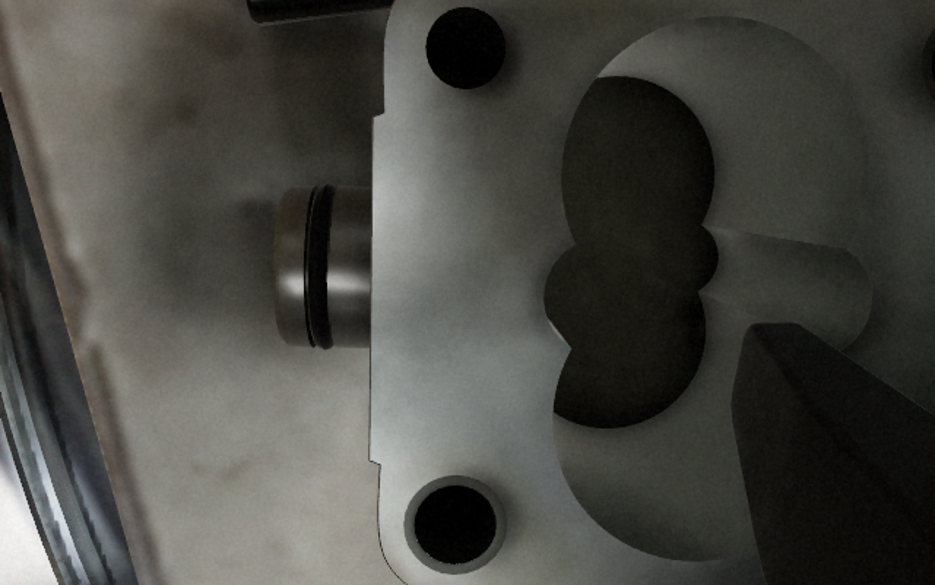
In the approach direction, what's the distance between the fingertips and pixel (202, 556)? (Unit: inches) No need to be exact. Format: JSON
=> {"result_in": 3}
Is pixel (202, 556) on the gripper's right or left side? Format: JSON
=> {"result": "left"}
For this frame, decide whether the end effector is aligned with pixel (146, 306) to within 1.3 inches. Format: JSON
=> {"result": false}
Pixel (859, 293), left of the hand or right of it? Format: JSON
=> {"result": "right"}
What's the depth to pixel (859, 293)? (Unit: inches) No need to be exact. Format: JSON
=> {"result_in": 5}
